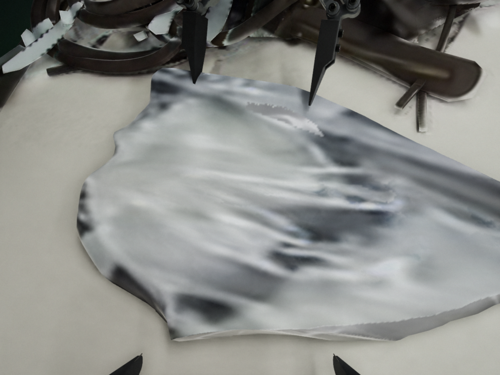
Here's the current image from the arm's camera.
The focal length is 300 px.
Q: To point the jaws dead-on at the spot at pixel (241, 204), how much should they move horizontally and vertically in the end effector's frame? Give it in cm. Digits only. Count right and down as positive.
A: 0.1, -7.7
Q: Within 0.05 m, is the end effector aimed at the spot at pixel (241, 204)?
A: No
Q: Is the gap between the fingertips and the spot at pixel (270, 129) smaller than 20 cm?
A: Yes
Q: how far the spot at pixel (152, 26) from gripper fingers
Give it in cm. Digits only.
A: 28.6
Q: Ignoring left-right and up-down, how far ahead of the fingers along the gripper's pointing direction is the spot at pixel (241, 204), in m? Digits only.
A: 0.053
